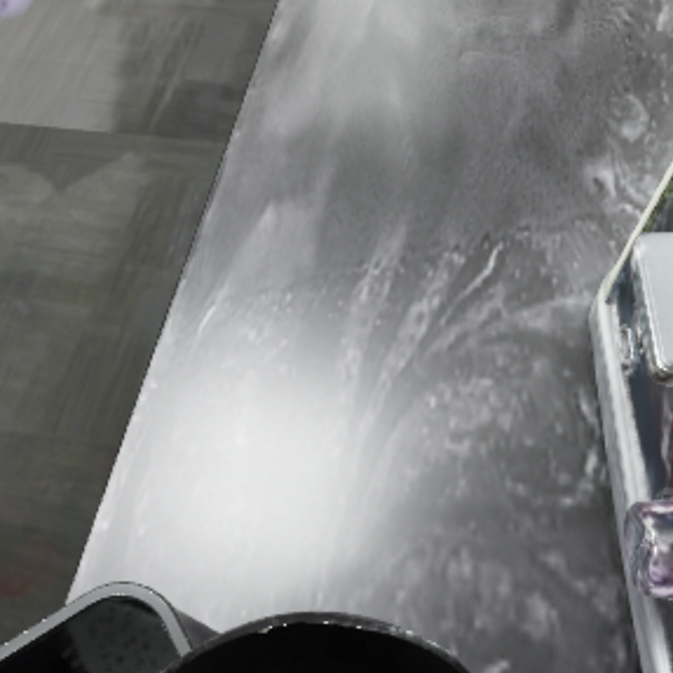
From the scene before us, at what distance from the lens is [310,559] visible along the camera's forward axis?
271 mm

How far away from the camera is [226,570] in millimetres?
272

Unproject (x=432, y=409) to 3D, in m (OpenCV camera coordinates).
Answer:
(0.037, 0.028, 0.290)

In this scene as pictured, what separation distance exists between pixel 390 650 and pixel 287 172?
27.3 centimetres

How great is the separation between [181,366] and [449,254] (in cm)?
12.2

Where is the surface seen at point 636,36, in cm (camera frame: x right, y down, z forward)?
(14.5, -14.6, 36.0)

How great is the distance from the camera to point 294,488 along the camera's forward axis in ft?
0.927

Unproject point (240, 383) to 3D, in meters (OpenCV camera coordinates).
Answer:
(-0.039, 0.019, 0.304)

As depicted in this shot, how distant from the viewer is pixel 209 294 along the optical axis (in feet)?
1.064

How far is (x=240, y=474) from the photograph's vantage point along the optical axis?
0.287m

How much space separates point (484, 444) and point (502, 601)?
2.18 inches

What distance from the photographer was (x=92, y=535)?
11.17 inches

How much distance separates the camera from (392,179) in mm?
340

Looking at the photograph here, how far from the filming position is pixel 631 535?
0.696 ft

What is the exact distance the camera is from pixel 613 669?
0.245m
